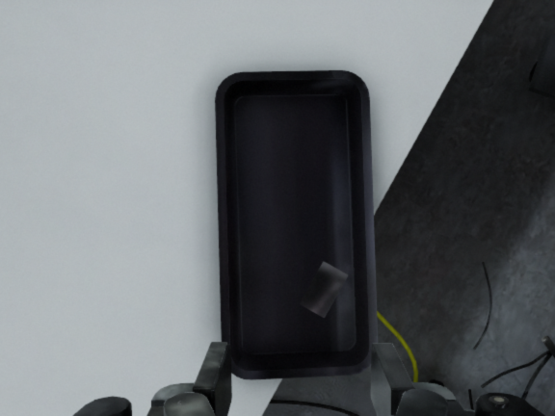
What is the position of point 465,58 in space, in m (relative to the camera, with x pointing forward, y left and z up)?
(1.226, -0.451, 0.359)

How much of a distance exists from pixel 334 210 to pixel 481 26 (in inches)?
40.06

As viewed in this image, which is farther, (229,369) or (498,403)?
(229,369)

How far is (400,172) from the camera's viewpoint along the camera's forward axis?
3.987 feet

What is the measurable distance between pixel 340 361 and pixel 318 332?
1.19 inches

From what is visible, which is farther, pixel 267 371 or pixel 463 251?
pixel 463 251

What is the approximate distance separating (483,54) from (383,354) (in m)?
1.223

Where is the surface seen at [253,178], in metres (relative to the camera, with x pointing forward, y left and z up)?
(0.423, 0.019, 0.024)

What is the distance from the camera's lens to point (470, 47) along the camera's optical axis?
4.024ft

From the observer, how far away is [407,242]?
121.1 centimetres

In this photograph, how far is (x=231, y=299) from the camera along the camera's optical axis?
401 mm

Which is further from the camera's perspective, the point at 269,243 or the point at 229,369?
the point at 269,243

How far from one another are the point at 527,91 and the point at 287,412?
951mm

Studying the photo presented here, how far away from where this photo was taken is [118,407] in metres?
0.135

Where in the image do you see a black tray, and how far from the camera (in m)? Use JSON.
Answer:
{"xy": [288, 170], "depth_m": 0.424}

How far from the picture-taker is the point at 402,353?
1204 mm

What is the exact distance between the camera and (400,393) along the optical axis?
0.488 ft

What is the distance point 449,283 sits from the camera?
3.971 feet
